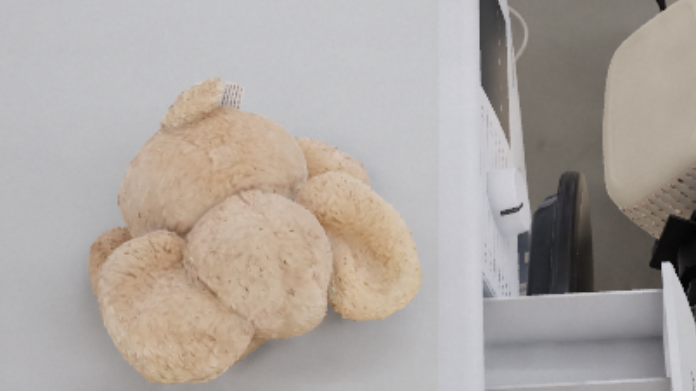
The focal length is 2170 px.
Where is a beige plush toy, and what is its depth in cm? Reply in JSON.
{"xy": [264, 239], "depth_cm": 148.8}
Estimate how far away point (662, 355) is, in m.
1.655
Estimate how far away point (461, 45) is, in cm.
178.2
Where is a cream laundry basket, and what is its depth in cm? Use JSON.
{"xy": [651, 135], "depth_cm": 243.3}
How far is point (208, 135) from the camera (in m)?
1.559
